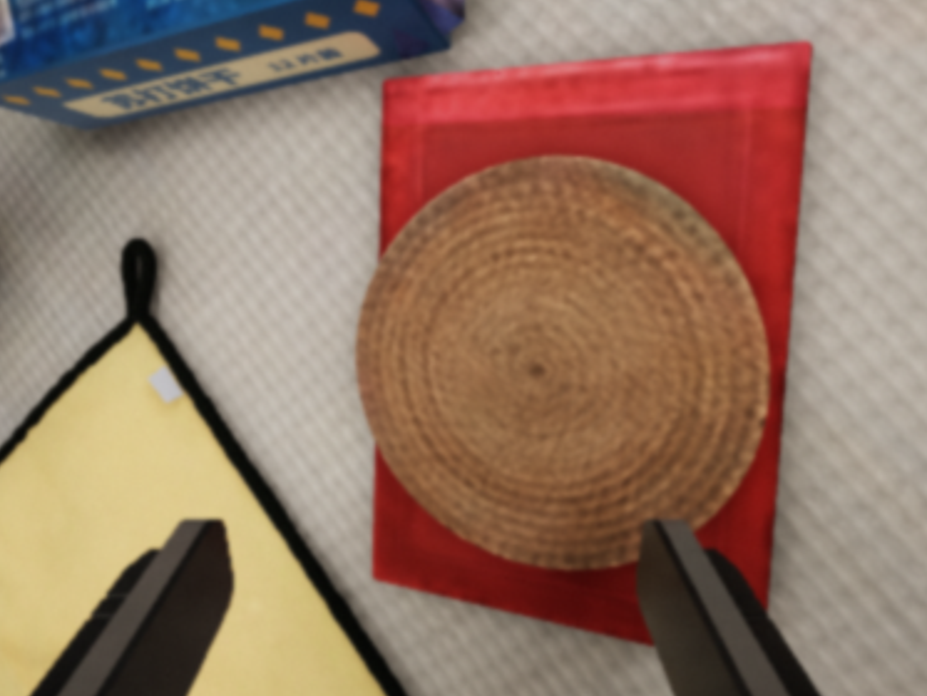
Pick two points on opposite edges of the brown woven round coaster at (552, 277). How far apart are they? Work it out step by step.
Actual size ≈ 15.5 cm
Edge pixels: (380, 454), (742, 273)
Size in pixels = √((742 - 380)² + (454 - 273)²) = 405 px
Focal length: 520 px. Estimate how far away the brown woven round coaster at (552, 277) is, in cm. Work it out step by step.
Distance = focal length · actual size / size in pixels = 520 · 15.5 / 405 = 19.9 cm
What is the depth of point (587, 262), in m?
0.19
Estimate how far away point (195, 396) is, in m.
0.26
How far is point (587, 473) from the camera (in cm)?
19.5
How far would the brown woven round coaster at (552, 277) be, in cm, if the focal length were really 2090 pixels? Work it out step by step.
Distance = focal length · actual size / size in pixels = 2090 · 15.5 / 405 = 80.0 cm
